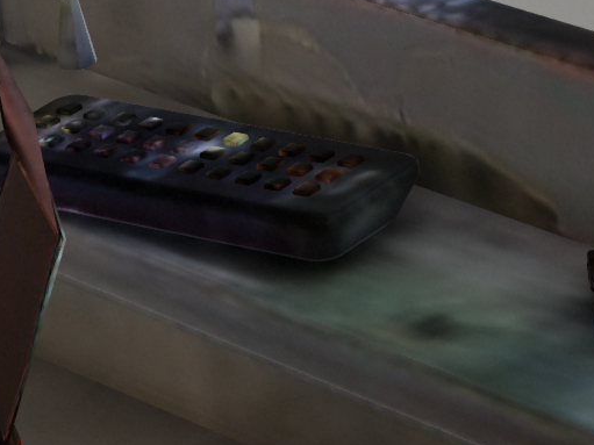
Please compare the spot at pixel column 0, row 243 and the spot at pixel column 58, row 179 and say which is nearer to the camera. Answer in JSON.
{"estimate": "spot at pixel column 0, row 243"}

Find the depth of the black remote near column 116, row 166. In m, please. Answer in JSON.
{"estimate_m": 1.28}

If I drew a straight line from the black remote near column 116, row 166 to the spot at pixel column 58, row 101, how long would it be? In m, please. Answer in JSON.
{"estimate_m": 0.06}

